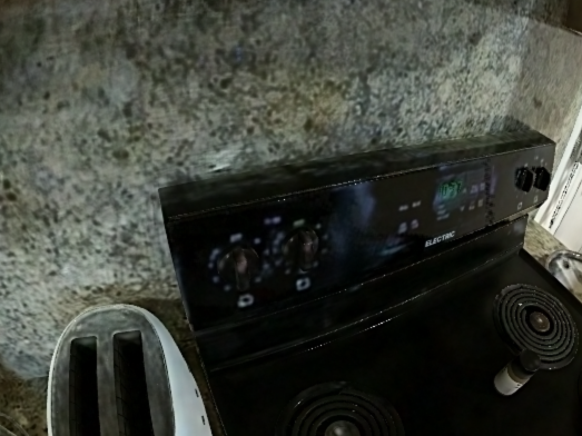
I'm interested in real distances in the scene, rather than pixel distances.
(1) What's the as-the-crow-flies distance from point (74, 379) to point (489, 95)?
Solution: 73.0 cm.
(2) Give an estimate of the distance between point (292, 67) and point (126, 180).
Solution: 21.7 cm.
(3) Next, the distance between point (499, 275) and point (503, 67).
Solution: 42.8 cm.
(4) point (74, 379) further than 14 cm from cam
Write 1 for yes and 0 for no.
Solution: 1
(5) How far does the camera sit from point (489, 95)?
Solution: 50.4 cm.
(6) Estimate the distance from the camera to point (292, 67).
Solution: 35.1 cm.
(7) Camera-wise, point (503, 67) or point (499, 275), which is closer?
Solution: Point (503, 67).
